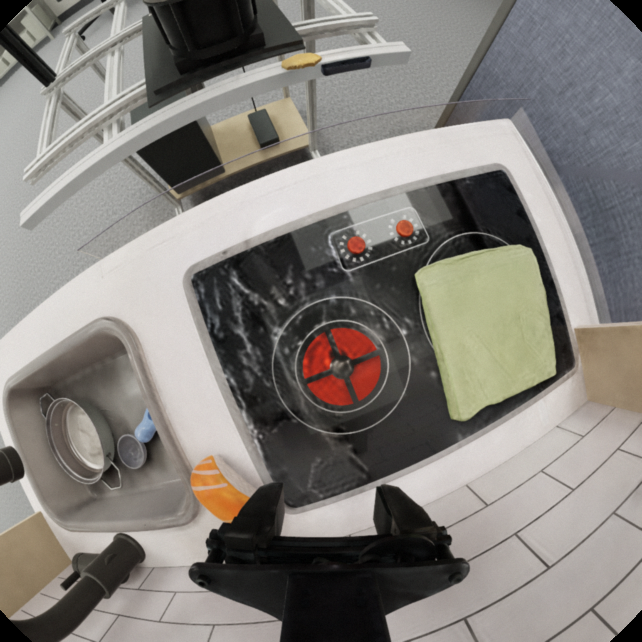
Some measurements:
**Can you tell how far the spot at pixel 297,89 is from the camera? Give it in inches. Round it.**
Estimated at 34 inches.

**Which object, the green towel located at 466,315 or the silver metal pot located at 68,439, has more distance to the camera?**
It's the silver metal pot.

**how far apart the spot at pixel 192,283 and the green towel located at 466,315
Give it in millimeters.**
roughly 189 millimeters

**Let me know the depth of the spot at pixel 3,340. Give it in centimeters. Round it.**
Depth: 19 centimeters.

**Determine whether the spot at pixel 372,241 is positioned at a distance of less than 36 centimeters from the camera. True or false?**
true

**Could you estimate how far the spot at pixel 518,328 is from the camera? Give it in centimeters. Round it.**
Roughly 18 centimeters from the viewpoint.

